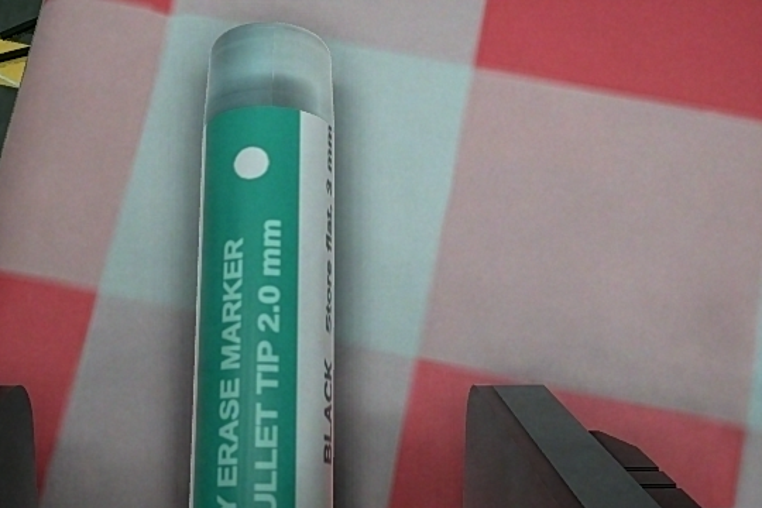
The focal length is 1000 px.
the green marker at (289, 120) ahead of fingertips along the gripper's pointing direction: 2.7 centimeters
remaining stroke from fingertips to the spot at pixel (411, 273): 3.4 centimeters
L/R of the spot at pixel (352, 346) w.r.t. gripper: Right
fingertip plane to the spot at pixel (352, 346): 3.0 centimeters
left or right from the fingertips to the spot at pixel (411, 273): Right
